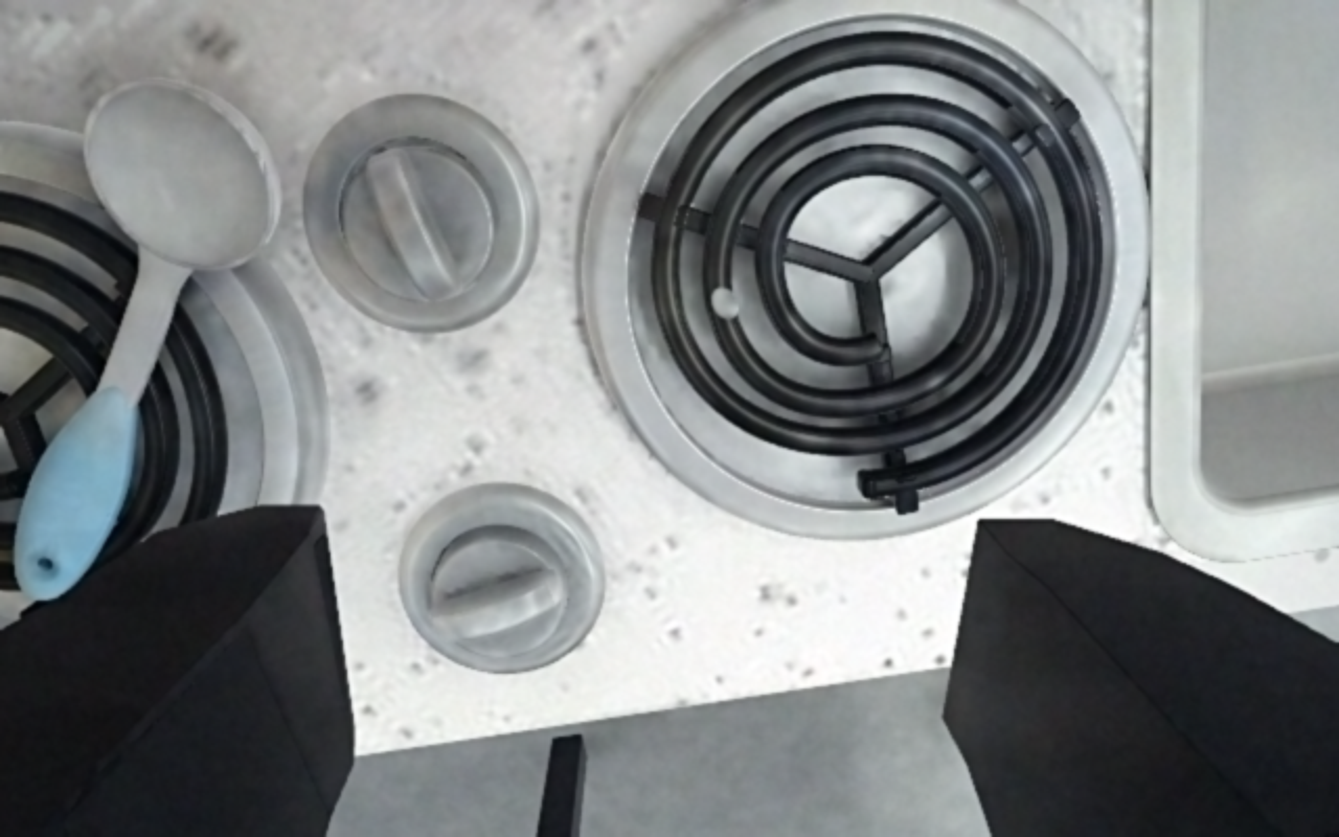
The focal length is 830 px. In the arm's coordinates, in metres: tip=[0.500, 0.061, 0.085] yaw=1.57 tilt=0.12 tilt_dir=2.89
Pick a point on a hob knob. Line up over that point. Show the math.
Hob knob: at (425, 197)
Going straight down, the gripper lands at: (650, 343)
Gap right in the image ≈ -0.049 m
Gap up in the image ≈ 0.034 m
Image right, in the arm's axes = (cos(yaw), sin(yaw)) = (cos(1.57), sin(1.57)) = (0.001, 1.000)
Image up, in the arm's axes = (-sin(yaw), cos(yaw)) = (-1.000, 0.001)
Move = gap right * image right + gap up * image up = -0.049 * (0.001, 1.000) + 0.034 * (-1.000, 0.001) = (-0.034, -0.049) m
Target = tip + move = (0.500, 0.061) + (-0.034, -0.049) = (0.466, 0.012) m
Distance to move = sqrt((-0.034)^2 + (-0.049)^2) = 0.060 m
Lined up to begin with (within 0.02 m)? 0.060 >= 0.02, so no
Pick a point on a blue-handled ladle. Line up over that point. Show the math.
Blue-handled ladle: at (193, 210)
Going straight down, the gripper lands at: (650, 343)
Gap right in the image ≈ -0.097 m
Gap up in the image ≈ 0.032 m
Image right, in the arm's axes = (cos(yaw), sin(yaw)) = (cos(1.57), sin(1.57)) = (0.001, 1.000)
Image up, in the arm's axes = (-sin(yaw), cos(yaw)) = (-1.000, 0.001)
Move = gap right * image right + gap up * image up = -0.097 * (0.001, 1.000) + 0.032 * (-1.000, 0.001) = (-0.032, -0.097) m
Target = tip + move = (0.500, 0.061) + (-0.032, -0.097) = (0.468, -0.036) m
Distance to move = sqrt((-0.032)^2 + (-0.097)^2) = 0.102 m
Lined up to begin with (within 0.02 m)? 0.102 >= 0.02, so no
